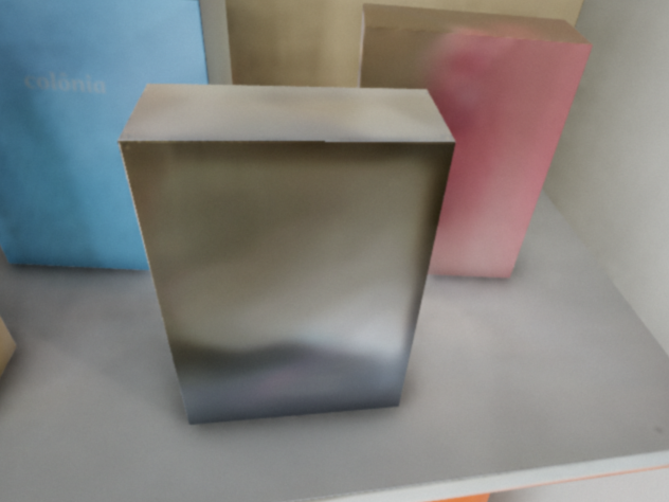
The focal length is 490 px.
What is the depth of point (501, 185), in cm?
23.1
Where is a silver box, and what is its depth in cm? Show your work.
Pixel: (258, 296)
Endpoints: (146, 254), (431, 254)
Apparent size = 431 - 146 = 285 px
Real size ≈ 8.2 cm
Distance = focal length × real size / apparent size = 490 × 8.2 / 285 = 14.1 cm
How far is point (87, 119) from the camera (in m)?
0.199
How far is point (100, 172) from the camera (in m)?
0.214
